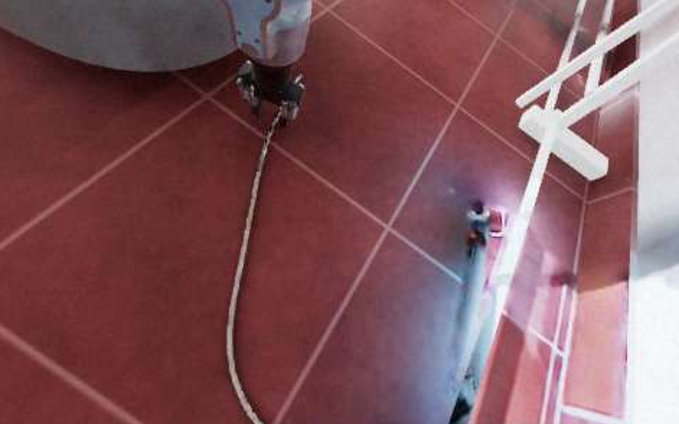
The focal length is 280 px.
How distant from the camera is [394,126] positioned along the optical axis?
599mm

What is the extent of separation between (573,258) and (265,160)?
68.2cm

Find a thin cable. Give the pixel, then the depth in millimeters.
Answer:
[242,398], 351 millimeters

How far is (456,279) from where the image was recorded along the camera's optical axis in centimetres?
50.8

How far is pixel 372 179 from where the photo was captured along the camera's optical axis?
53.3 centimetres

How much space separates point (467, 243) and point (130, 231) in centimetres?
56.2

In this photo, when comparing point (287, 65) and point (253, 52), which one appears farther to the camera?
point (287, 65)

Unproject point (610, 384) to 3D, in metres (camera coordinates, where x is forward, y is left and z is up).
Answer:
(0.439, -0.424, -0.269)

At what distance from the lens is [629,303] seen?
1.589ft

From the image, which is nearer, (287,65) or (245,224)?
(287,65)

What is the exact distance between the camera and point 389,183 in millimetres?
541

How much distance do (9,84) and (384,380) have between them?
69.9cm

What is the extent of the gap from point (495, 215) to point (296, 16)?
21.00 inches

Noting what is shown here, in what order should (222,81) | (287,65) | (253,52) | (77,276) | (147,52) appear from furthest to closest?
(222,81)
(147,52)
(77,276)
(287,65)
(253,52)

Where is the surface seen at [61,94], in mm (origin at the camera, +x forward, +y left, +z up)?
(423, 424, 179)

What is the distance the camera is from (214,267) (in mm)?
400

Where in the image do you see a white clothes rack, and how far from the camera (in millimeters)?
(590,166), 702 millimeters

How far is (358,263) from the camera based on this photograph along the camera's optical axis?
1.524 ft

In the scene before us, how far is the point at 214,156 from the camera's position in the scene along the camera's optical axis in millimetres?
458
